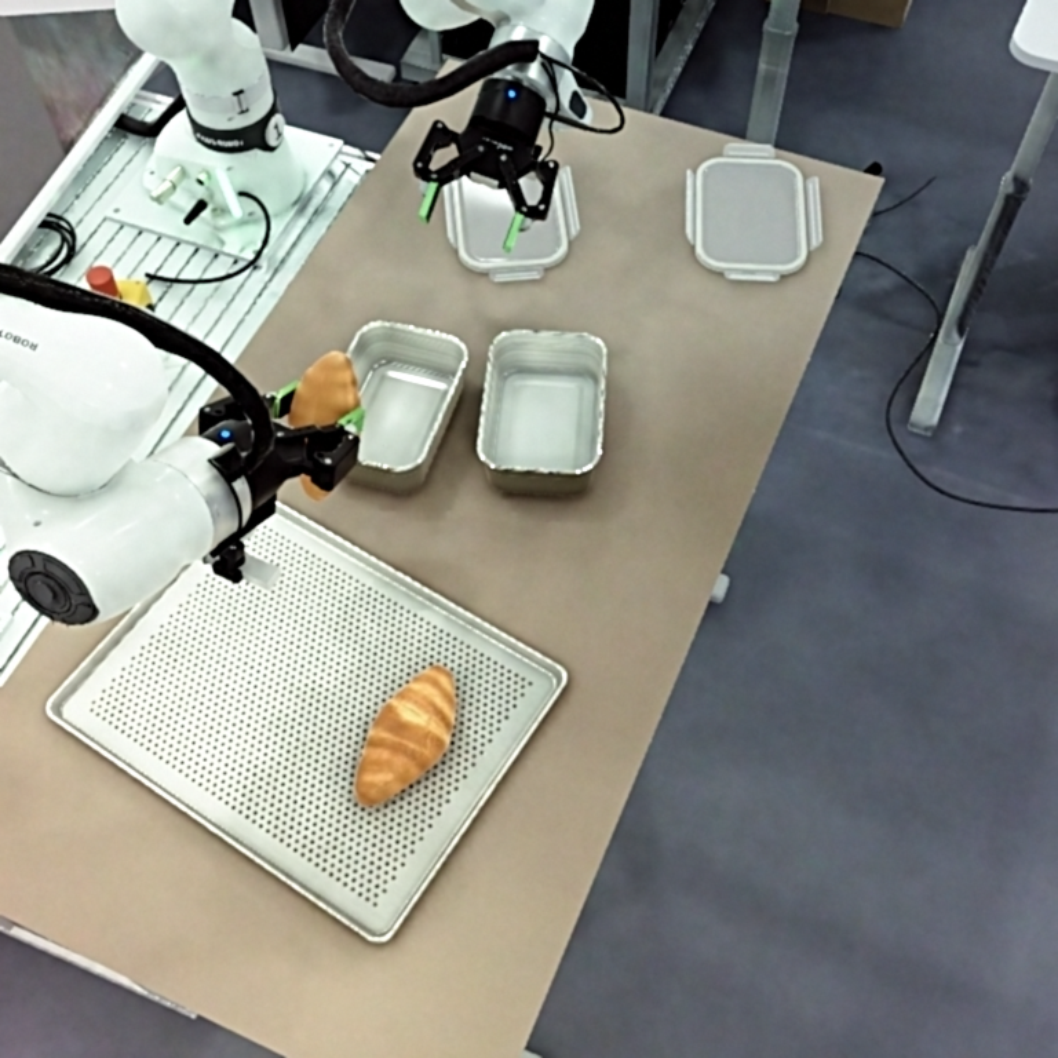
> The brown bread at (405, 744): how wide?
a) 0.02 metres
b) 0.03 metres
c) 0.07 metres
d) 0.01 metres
c)
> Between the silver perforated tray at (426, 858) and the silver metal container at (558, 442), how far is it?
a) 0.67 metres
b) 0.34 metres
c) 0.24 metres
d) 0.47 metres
d)
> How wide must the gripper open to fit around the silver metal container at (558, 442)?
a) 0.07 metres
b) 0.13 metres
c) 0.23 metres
b)
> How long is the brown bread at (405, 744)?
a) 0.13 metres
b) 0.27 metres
a)
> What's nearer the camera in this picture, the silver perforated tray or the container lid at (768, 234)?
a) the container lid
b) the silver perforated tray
b)
